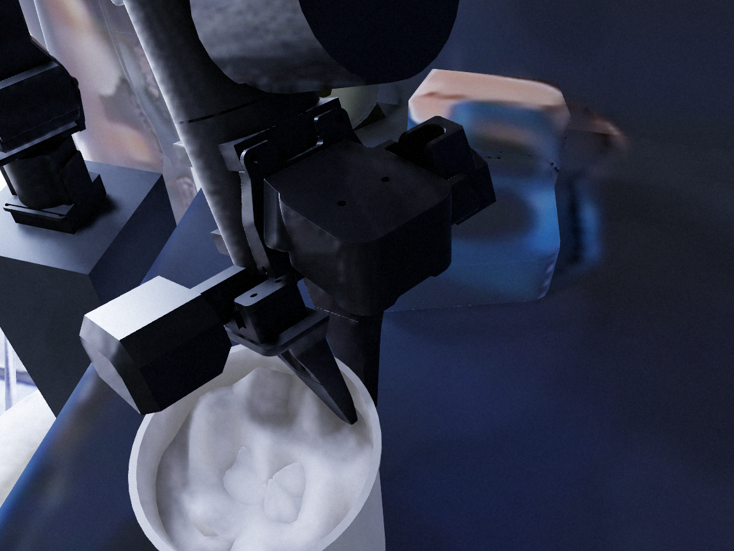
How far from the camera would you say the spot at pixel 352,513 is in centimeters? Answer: Relative to the camera, the spot at pixel 352,513 sits at a depth of 28.5 cm.
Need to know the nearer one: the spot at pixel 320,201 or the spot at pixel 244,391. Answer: Looking at the spot at pixel 320,201 and the spot at pixel 244,391, what sits nearer the lens is the spot at pixel 320,201.
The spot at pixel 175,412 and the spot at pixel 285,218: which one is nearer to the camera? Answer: Looking at the spot at pixel 175,412 and the spot at pixel 285,218, what sits nearer the lens is the spot at pixel 285,218.
